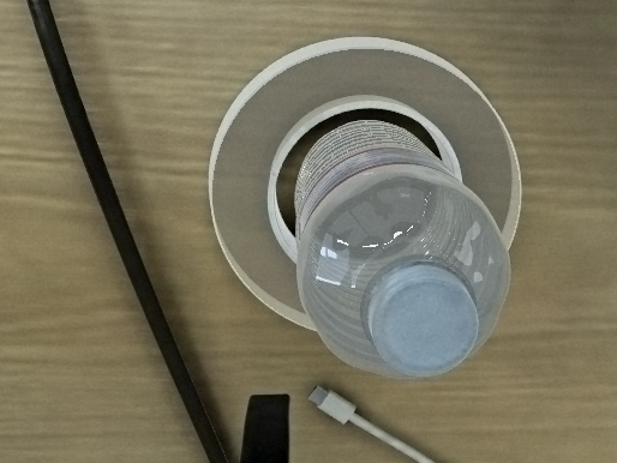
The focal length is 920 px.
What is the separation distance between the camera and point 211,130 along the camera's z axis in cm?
40.8

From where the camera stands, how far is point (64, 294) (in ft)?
1.389

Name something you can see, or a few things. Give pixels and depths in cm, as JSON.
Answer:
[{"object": "white charging cable", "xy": [345, 410], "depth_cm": 43.2}, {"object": "white translucent tape roll", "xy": [382, 65], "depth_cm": 37.4}]

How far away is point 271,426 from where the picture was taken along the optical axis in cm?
14.4

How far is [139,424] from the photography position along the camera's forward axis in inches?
17.27

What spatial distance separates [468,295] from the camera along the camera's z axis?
22.6 centimetres

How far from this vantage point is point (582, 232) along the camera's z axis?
1.382ft

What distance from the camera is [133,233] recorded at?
418mm
